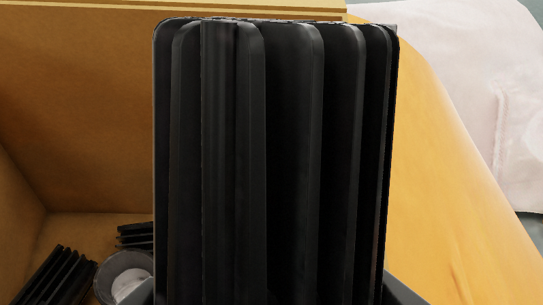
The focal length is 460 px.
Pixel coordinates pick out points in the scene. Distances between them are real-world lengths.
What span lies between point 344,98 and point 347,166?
11mm

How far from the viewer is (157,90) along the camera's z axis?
0.254 ft

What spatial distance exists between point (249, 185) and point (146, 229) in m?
0.362

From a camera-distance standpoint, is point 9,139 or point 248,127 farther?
point 9,139

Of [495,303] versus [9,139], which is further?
[9,139]

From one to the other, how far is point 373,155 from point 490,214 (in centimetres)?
19.4

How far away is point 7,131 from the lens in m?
0.355

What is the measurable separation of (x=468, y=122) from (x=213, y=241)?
18.23 inches

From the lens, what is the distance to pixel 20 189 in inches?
15.86

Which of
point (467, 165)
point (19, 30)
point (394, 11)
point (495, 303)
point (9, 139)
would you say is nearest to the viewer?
point (495, 303)

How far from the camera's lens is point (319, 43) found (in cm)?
6.4

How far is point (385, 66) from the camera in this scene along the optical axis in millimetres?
73

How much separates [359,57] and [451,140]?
20.5cm

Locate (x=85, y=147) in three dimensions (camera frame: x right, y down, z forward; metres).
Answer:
(-0.150, -0.004, 0.375)

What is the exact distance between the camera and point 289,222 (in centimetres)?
7.4

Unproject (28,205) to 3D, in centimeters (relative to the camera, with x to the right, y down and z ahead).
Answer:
(-21.9, 4.8, 41.8)

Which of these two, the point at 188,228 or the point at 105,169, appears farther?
the point at 105,169

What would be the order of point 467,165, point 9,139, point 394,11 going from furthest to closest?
point 394,11 → point 9,139 → point 467,165

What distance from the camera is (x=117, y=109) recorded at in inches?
13.34

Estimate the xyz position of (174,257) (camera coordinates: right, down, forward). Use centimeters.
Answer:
(-1.6, 1.8, 7.9)

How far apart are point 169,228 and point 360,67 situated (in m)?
0.041

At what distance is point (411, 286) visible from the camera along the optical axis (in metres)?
0.177

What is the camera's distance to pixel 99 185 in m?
0.418
